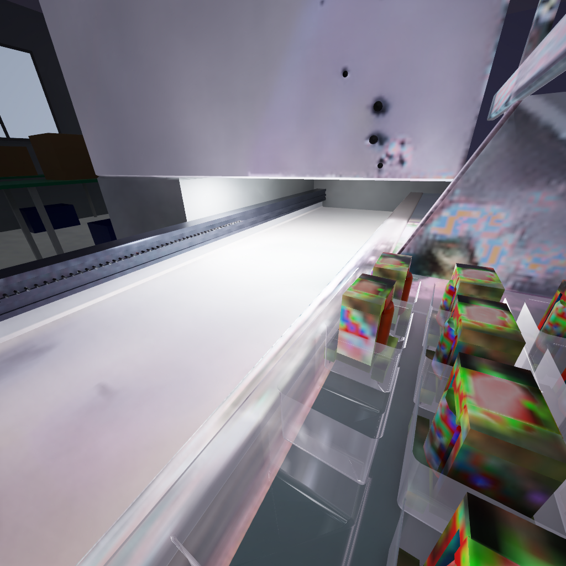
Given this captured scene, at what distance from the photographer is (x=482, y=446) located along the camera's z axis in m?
0.064

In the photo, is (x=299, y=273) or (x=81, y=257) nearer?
(x=81, y=257)

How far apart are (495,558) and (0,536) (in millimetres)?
245

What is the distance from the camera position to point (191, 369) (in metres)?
0.257

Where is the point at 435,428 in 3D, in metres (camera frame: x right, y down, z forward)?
(0.052, 0.049, 0.084)

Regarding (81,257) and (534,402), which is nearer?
(534,402)

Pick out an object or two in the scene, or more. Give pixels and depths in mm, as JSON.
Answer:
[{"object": "conveyor rails", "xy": [70, 265], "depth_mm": 337}]

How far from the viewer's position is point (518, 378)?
78mm

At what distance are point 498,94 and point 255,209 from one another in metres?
0.509

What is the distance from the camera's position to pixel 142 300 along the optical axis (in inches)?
15.24

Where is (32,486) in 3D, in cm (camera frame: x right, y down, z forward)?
(-16.8, 13.6, 16.6)

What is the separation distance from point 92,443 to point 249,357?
14.2cm

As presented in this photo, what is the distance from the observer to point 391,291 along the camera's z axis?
0.431ft

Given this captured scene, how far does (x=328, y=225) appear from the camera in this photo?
79.9 centimetres

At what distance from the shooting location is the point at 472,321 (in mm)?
105

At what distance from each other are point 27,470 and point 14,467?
0.036 feet

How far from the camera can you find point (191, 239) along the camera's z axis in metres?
0.505

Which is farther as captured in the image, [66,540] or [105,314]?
[105,314]
